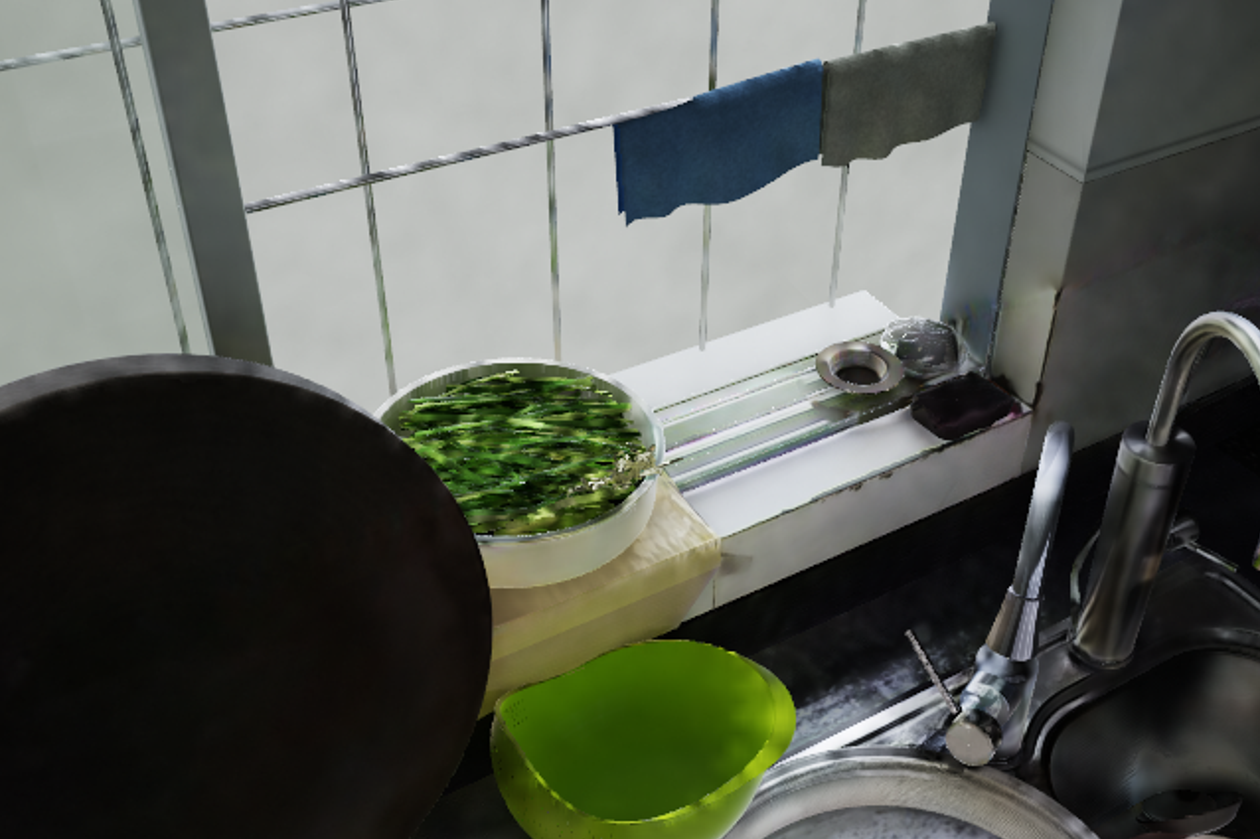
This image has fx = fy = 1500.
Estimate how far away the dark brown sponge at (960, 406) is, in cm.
134.7
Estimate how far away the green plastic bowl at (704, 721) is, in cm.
107.6
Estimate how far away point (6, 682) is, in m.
0.825
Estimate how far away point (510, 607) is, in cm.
106.5
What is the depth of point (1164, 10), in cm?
109.3
